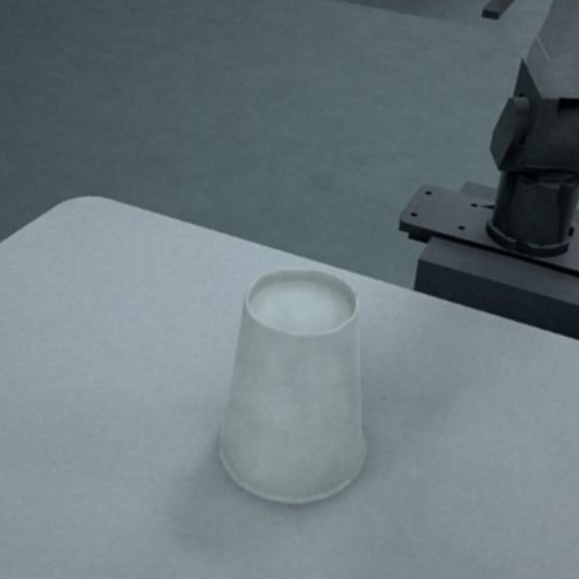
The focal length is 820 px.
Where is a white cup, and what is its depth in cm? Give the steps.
Location: (293, 322)
Edge pixels: (291, 268), (291, 504)
Size in the image = 504 - 268 = 236 px
True size: about 11.5 cm
Distance = focal length * true size / size in the image = 820 * 11.5 / 236 = 40.0 cm
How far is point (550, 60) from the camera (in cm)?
53.1
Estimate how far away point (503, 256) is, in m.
0.637
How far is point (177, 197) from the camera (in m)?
2.059
